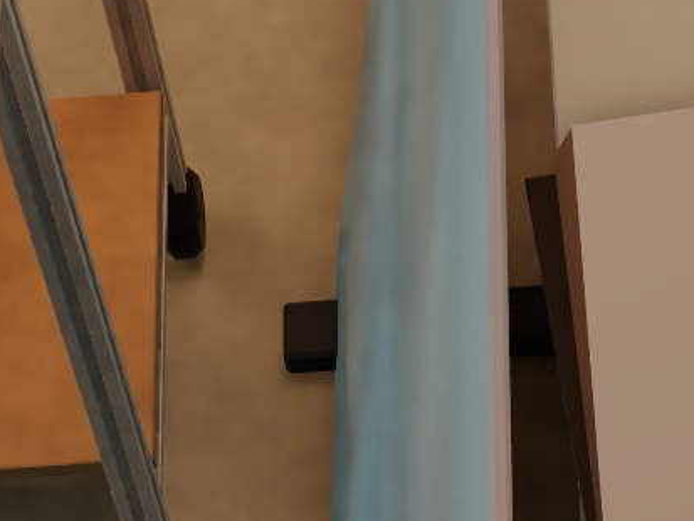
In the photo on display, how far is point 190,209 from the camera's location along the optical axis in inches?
71.87

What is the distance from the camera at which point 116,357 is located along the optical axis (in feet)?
4.939

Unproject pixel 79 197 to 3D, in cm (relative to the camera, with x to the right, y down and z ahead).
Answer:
(-14.2, -3.3, 169.5)

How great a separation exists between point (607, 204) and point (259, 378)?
2.812 feet

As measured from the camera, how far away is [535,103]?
75.57 inches

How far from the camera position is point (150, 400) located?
1.615m

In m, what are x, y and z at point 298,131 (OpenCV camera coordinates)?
(-0.029, -0.077, 1.925)

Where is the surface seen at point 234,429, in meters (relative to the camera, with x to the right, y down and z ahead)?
(-0.064, 0.096, 1.806)

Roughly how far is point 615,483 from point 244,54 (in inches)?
42.08

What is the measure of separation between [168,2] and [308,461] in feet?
1.165

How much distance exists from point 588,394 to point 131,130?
79.9 cm

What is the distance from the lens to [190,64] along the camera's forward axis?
1.965 metres

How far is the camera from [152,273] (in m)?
1.662

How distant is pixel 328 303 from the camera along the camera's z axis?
182.5 centimetres

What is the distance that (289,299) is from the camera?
185.4 centimetres

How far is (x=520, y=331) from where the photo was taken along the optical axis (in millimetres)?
1800
